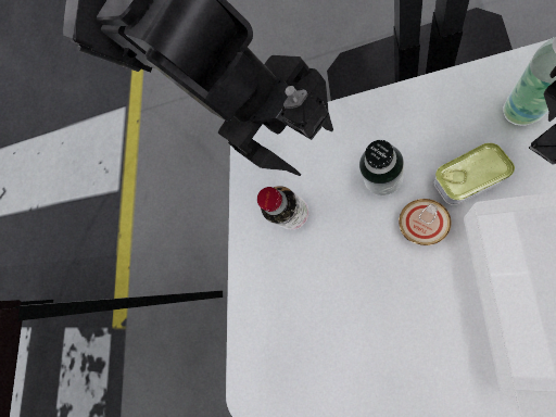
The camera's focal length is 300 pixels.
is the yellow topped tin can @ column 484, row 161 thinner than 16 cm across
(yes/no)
yes

